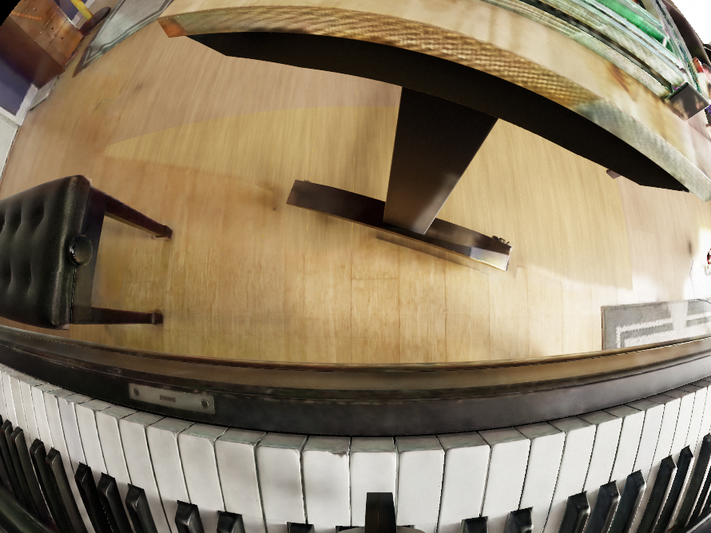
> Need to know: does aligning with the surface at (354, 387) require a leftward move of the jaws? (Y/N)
Y
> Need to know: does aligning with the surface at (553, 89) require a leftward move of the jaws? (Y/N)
N
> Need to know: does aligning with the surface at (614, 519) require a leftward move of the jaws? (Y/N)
N
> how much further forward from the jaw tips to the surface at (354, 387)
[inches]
It's 1.7in.
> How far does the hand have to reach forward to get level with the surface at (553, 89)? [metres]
0.044m more.
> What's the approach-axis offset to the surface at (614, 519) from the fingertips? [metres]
Close to 0.017m.
